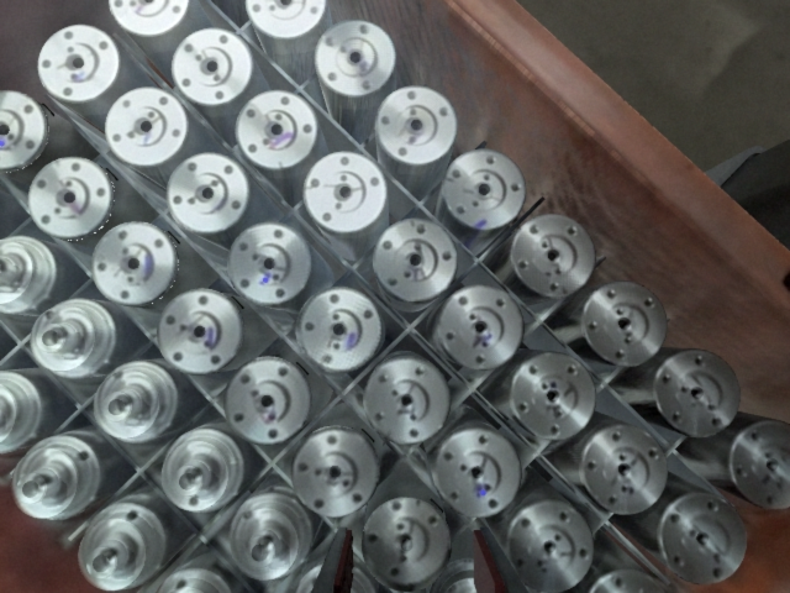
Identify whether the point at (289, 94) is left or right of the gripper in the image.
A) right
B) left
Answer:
B
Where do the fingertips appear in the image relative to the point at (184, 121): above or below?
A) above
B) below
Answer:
B
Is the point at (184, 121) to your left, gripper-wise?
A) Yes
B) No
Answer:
A
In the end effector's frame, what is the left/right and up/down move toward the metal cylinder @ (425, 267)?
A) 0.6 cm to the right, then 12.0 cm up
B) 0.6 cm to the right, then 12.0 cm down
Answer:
A
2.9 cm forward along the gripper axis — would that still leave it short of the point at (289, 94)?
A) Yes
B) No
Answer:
B
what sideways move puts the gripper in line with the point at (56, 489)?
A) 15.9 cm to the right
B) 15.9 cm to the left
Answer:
B
